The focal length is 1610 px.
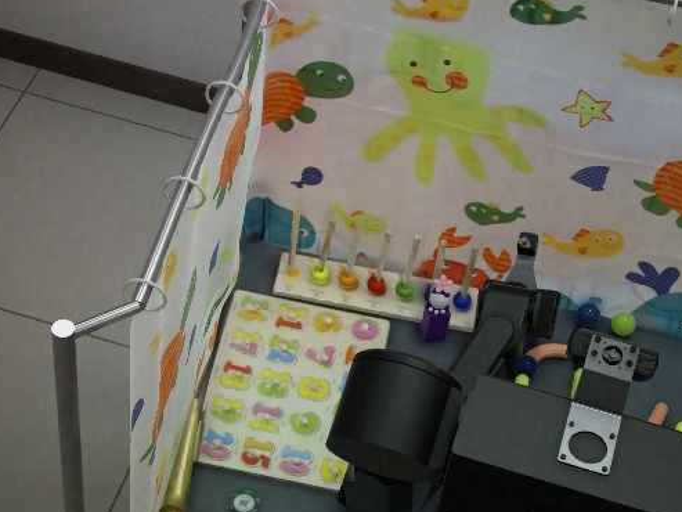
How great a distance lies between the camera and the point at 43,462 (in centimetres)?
301.5

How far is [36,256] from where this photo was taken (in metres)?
3.346

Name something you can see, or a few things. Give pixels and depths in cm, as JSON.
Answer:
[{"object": "wooden number puzzle board", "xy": [338, 341], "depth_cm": 231.6}, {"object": "wooden peg stacker", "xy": [293, 271], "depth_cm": 239.0}]

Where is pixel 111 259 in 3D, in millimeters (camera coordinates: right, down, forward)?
(-479, 7, 3360)

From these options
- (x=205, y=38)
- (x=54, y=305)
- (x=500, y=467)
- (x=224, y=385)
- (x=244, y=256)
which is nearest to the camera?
(x=500, y=467)

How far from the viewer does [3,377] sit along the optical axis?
10.291 feet

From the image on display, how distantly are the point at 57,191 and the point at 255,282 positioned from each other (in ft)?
3.956

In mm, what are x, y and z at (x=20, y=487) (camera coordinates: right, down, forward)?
(-593, 428, 2975)

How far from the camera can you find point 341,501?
2025 millimetres

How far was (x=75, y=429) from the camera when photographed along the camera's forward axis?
164.3cm

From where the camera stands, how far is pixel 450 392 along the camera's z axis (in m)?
1.672

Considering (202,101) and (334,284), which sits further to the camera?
(202,101)

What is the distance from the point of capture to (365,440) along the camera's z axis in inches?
64.15

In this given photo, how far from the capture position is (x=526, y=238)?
2.213 meters

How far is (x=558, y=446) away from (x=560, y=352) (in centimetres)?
71.7

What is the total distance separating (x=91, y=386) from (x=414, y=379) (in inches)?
62.85

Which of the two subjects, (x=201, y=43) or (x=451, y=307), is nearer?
(x=451, y=307)

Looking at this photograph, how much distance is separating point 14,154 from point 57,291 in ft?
1.334
